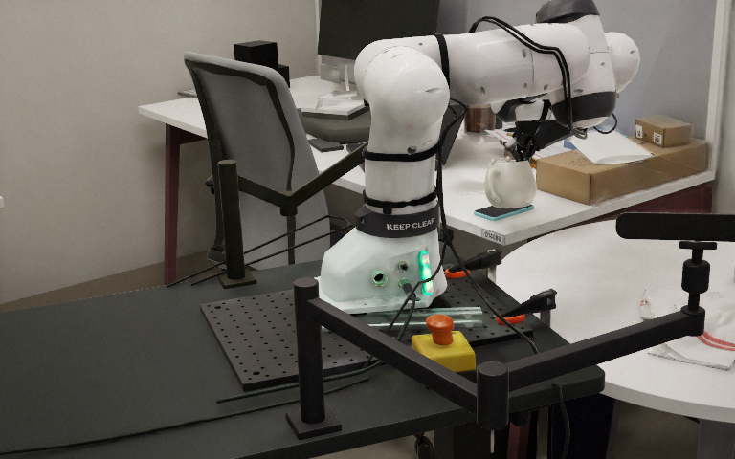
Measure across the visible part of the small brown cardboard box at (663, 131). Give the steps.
Actual size ≈ 14.6 cm
Endpoints: (635, 131), (690, 131)
Apparent size = 690 − 635 = 55 px
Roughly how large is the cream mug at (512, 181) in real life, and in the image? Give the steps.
Actual size ≈ 11.3 cm
Endpoints: (484, 181), (535, 181)
Apparent size = 535 − 484 = 51 px
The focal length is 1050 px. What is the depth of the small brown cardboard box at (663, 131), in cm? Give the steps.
Depth = focal length × actual size / apparent size = 1050 × 14.6 / 55 = 278.7 cm
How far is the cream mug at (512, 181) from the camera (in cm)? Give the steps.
Depth = focal length × actual size / apparent size = 1050 × 11.3 / 51 = 232.6 cm
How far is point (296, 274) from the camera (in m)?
1.876
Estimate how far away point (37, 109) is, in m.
3.609
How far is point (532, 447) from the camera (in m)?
2.723
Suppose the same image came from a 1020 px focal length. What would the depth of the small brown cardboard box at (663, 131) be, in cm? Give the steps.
Depth = focal length × actual size / apparent size = 1020 × 14.6 / 55 = 270.8 cm
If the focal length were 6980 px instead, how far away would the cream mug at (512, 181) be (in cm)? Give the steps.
Depth = focal length × actual size / apparent size = 6980 × 11.3 / 51 = 1546.5 cm
